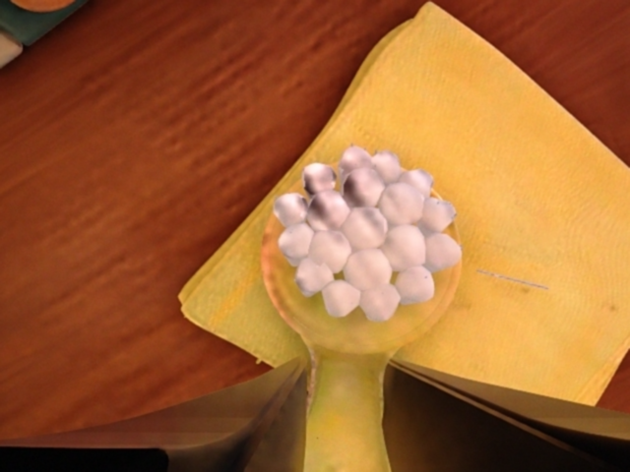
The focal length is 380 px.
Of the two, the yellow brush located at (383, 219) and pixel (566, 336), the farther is pixel (566, 336).
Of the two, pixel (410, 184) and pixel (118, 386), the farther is pixel (118, 386).
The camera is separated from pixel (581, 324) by 103 mm.
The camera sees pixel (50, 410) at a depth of 109 mm.
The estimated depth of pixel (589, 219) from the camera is 102 mm.
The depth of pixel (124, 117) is 103 mm.
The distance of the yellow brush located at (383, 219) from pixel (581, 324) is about 76 mm.
